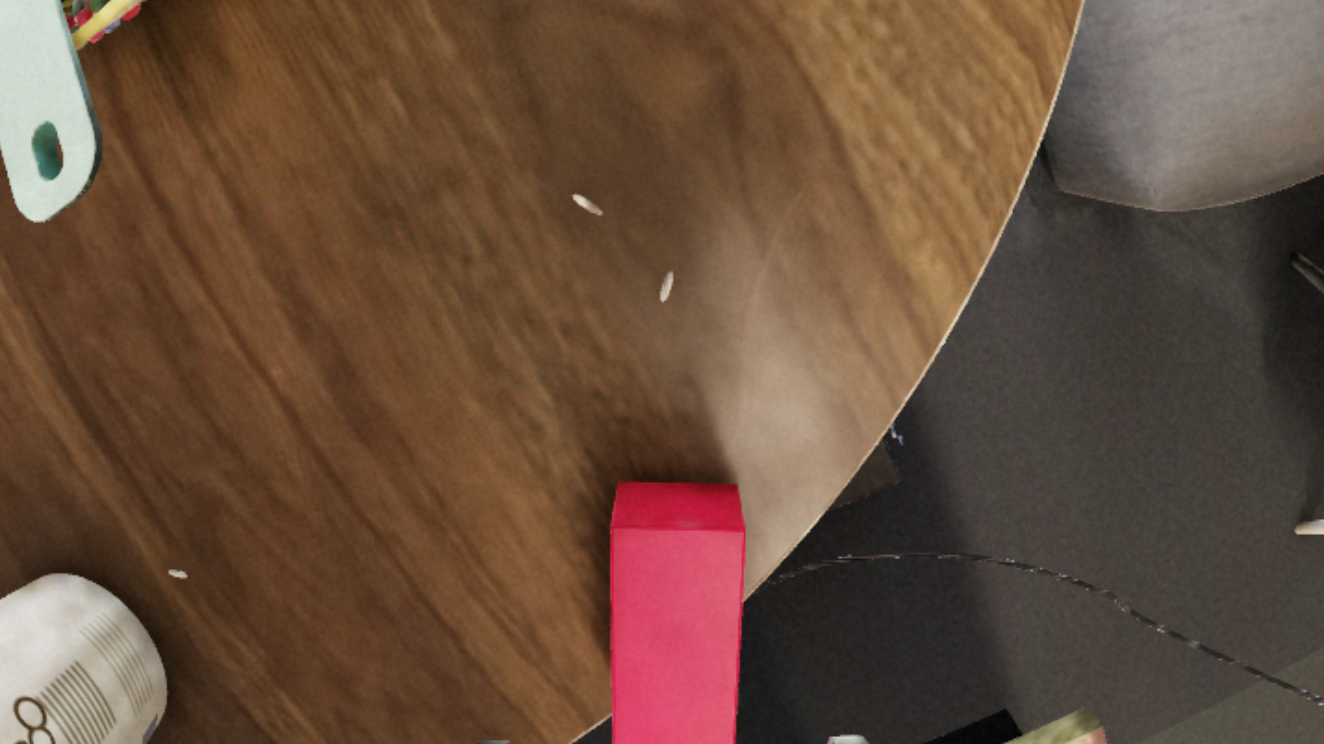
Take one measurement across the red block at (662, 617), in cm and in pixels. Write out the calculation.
Real size ≈ 2.9 cm
Endpoints: (610, 617), (741, 617)
Size in the image = 741 - 610 = 131 px
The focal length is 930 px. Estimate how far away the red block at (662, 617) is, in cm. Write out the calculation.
Distance from the camera = focal length × real size / size in the image = 930 × 2.9 / 131 = 20.6 cm
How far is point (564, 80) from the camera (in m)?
0.200
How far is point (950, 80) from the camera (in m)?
0.199
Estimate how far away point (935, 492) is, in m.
1.319
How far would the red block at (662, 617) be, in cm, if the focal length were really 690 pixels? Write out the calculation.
Distance from the camera = focal length × real size / size in the image = 690 × 2.9 / 131 = 15.3 cm
